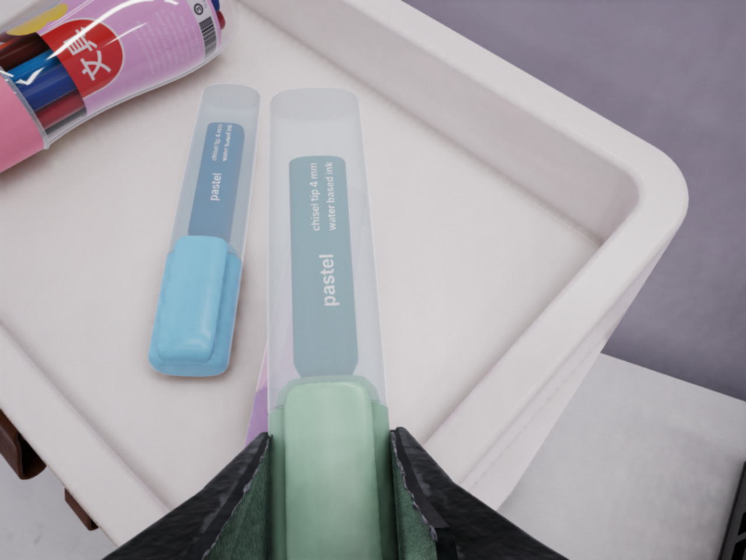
**Within 0.8 inches, is the end effector aimed at the blue capped marker at pixel (x=218, y=140)? Return a boolean.**
false

**how far ahead along the gripper direction is the blue capped marker at pixel (x=218, y=140)
In inches, please.**
5.4 inches

**Estimate the straight-line distance from the gripper tips to the green capped marker at pixel (x=308, y=161). In inches, please.**
2.4 inches

